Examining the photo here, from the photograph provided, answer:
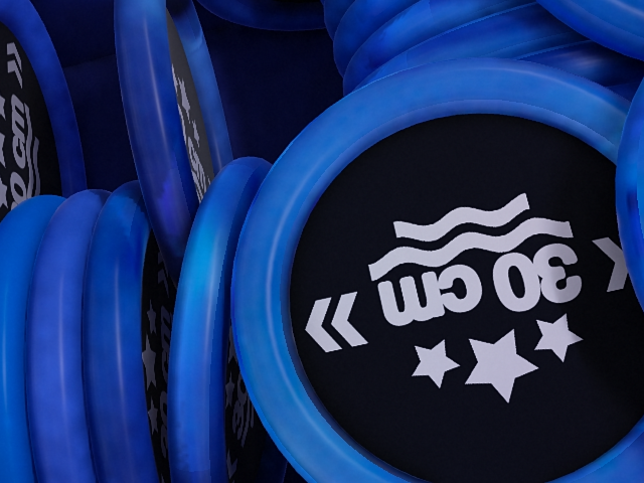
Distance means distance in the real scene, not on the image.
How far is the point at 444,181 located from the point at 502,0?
14.8 cm

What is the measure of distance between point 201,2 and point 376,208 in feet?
1.149

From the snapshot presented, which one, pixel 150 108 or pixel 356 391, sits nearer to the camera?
pixel 356 391

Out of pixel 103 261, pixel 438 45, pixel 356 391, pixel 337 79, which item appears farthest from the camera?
pixel 337 79

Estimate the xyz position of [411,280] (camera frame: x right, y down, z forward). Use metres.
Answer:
(0.054, 0.024, 0.586)

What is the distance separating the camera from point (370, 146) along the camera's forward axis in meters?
0.612

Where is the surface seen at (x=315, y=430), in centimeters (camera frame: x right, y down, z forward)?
(-0.4, 10.8, 55.1)

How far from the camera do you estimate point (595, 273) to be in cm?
57.6

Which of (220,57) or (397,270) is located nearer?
(397,270)

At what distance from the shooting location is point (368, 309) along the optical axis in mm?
584

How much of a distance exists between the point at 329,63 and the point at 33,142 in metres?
0.306

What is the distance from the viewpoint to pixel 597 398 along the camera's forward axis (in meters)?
0.556

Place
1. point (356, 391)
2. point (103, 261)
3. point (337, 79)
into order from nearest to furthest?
point (356, 391)
point (103, 261)
point (337, 79)

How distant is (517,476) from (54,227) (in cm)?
33.4

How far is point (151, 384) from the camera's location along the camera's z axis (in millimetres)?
686

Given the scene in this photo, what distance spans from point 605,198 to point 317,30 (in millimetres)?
470

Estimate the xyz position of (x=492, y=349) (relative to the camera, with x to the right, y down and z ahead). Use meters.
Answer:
(0.101, 0.064, 0.570)

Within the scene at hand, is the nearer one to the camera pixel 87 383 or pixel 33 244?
pixel 87 383

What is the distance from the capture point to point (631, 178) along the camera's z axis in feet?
1.726

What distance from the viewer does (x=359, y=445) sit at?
56.0 centimetres

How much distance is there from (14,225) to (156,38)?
0.515 feet

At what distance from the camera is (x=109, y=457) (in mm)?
579

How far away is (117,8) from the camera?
661 mm
